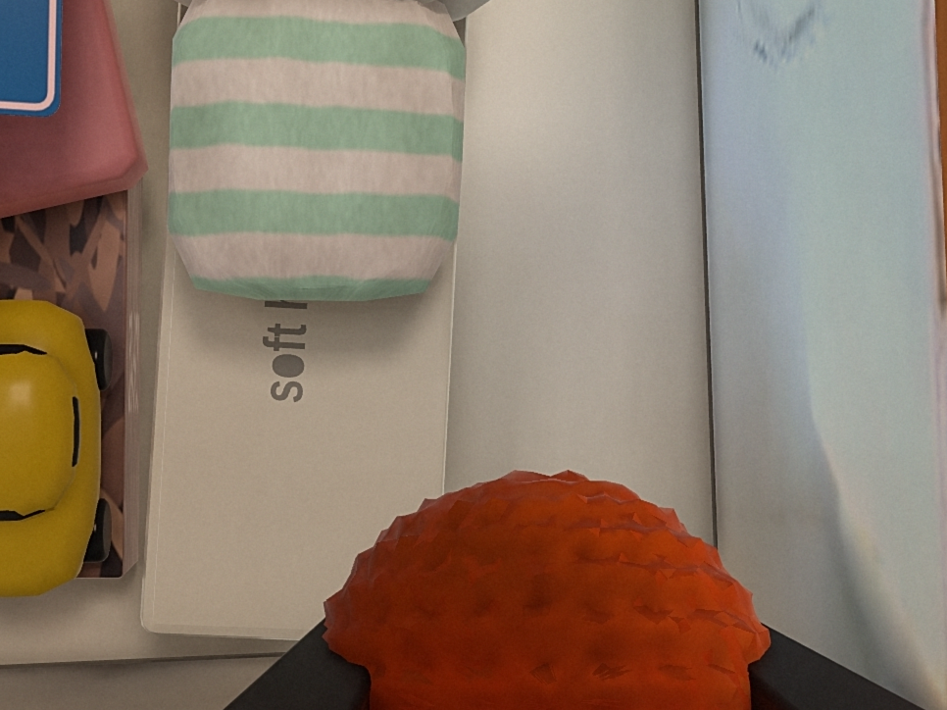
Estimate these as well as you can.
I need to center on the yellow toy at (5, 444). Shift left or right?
Left.

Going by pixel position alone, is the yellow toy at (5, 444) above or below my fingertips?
Above.

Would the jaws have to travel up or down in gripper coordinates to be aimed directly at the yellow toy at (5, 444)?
Down.

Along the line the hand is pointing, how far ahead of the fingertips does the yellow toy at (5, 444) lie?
Approx. 9.3 cm.

